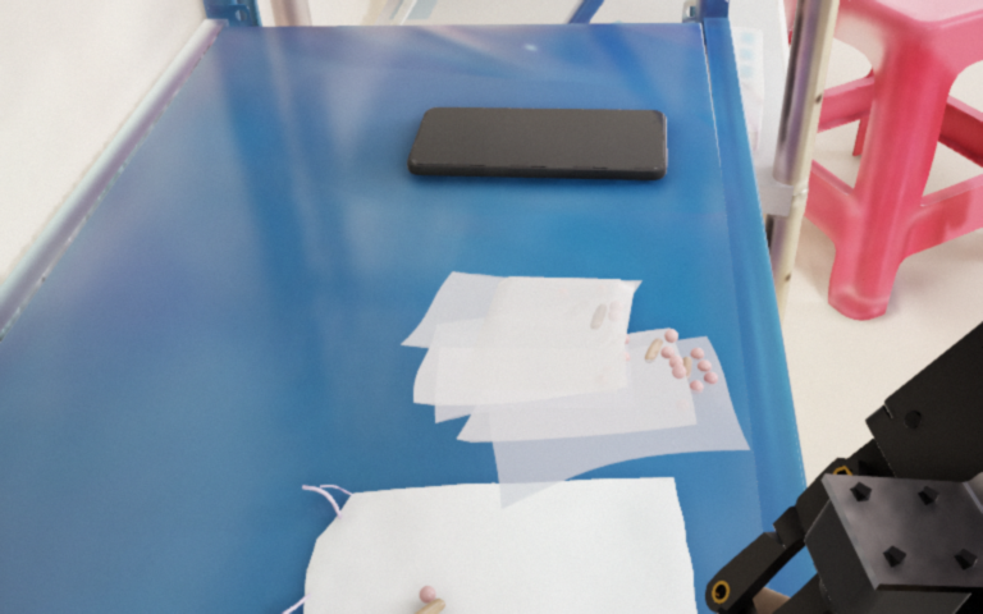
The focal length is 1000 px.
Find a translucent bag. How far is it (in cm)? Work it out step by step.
Pixel: (585, 340)
Opposite edges: (480, 332), (625, 336)
Size in the image = √((625 - 480)² + (336 - 332)²) = 145 px
Actual size ≈ 6.6 cm
Depth = focal length · actual size / size in the image = 1000 · 6.6 / 145 = 45.5 cm
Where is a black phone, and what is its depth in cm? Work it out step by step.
Pixel: (440, 154)
Opposite edges: (414, 141), (666, 145)
Size in the image = √((666 - 414)² + (145 - 141)²) = 252 px
Actual size ≈ 15.2 cm
Depth = focal length · actual size / size in the image = 1000 · 15.2 / 252 = 60.3 cm
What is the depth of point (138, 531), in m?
0.402
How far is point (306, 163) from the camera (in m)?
0.615
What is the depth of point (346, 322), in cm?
49.5
